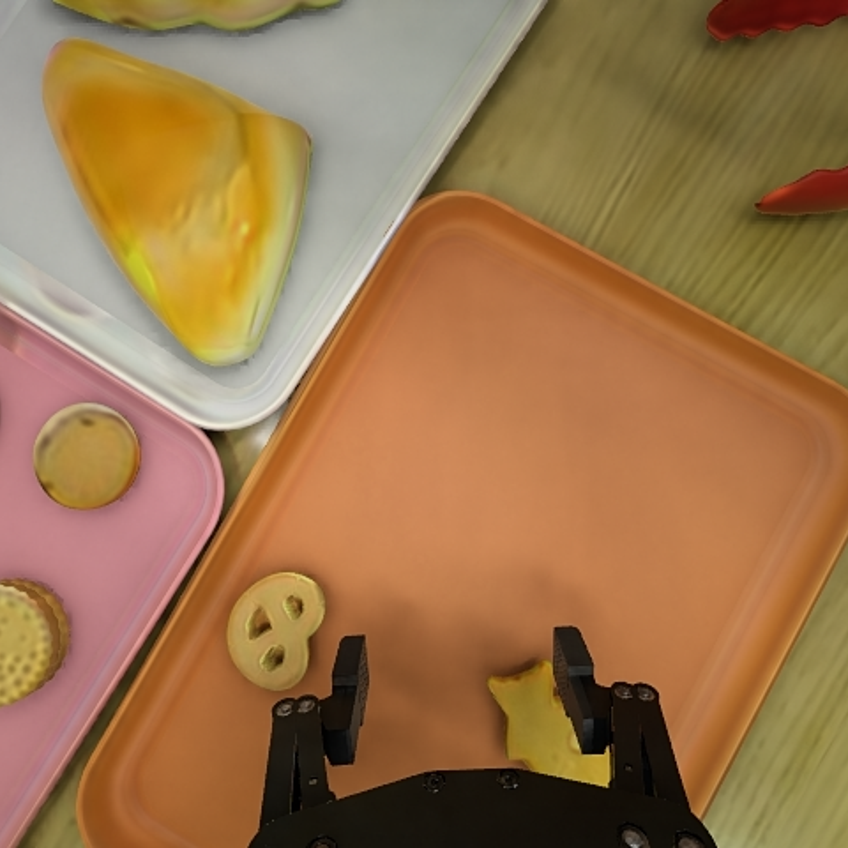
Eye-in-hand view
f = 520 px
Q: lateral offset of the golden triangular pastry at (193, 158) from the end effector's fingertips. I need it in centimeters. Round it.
9 cm left
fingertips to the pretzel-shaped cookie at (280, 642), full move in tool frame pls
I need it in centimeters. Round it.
7 cm left / 2 cm down / 4 cm forward
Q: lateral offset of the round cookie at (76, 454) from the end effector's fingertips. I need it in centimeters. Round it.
15 cm left
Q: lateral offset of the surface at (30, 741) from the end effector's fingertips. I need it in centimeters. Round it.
17 cm left
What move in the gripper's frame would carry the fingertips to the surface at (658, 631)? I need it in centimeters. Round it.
8 cm right / 2 cm down / 4 cm forward
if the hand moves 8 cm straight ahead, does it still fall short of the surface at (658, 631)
No
